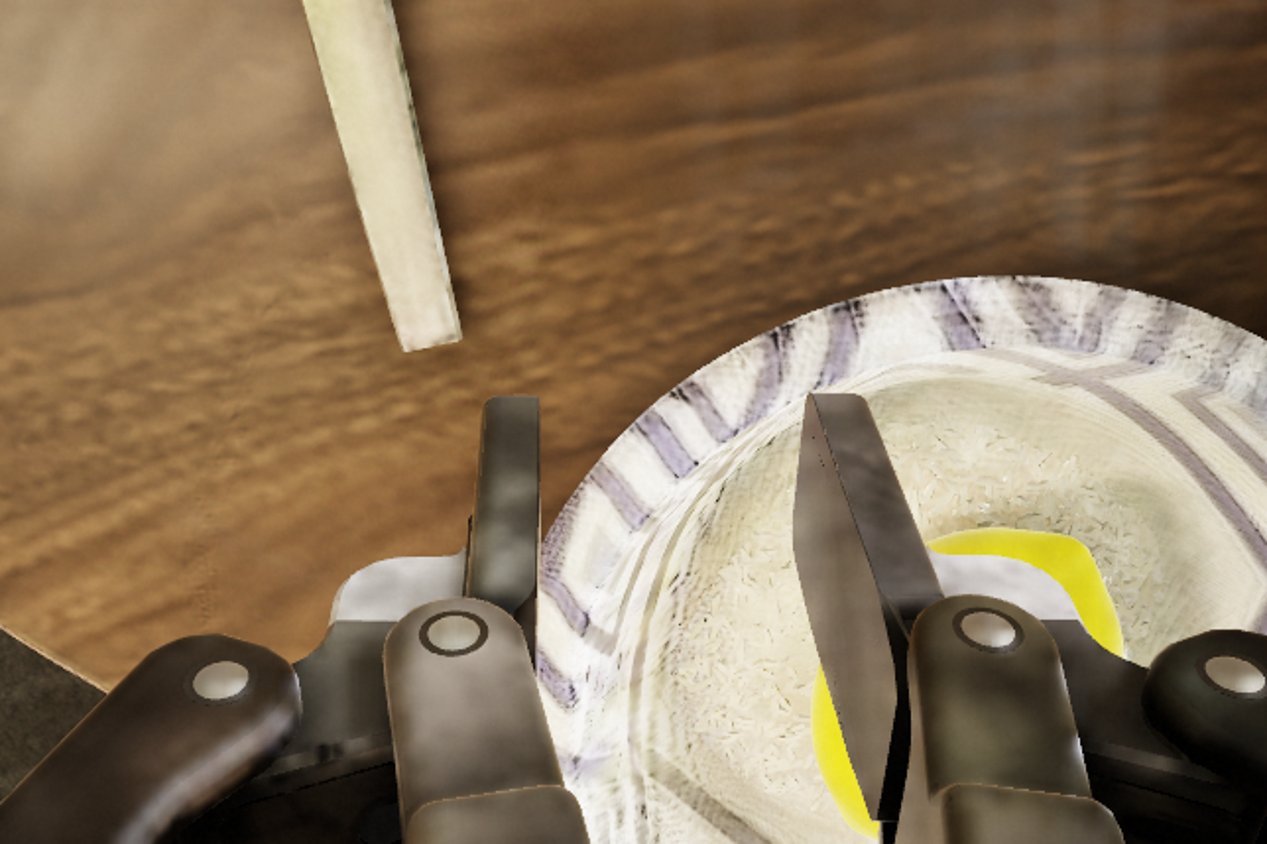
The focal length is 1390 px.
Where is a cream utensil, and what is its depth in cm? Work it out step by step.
Location: (368, 101)
Opposite edges: (348, 176), (424, 155)
Apparent size = √((424 − 348)² + (176 − 155)²) = 79 px
Physical size ≈ 1.3 cm
Distance from the camera = focal length × physical size ÷ apparent size = 1390 × 1.3 ÷ 79 = 22.9 cm
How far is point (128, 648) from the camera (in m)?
0.266
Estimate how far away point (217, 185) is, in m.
0.236
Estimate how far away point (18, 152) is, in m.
0.235
